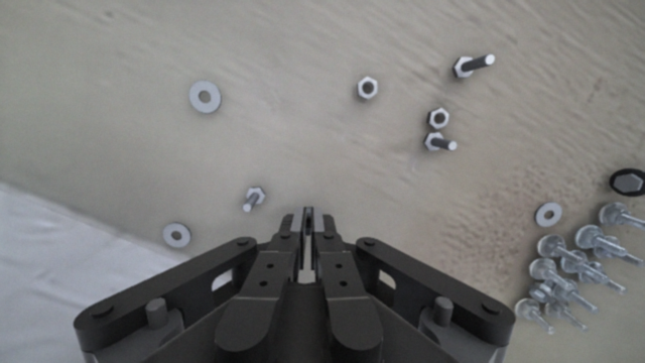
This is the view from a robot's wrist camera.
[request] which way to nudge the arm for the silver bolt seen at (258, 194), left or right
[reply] left
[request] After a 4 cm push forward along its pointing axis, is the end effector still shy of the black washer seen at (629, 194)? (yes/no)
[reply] No.
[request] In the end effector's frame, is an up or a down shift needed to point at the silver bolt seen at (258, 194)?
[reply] up
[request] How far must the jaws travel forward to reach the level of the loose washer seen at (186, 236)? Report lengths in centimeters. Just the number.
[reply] 2.6
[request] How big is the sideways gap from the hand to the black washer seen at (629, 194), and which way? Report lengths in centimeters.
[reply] 22.6 to the right
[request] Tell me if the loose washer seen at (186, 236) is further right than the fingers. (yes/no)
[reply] No.
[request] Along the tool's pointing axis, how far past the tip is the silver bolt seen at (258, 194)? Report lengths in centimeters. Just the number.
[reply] 2.3
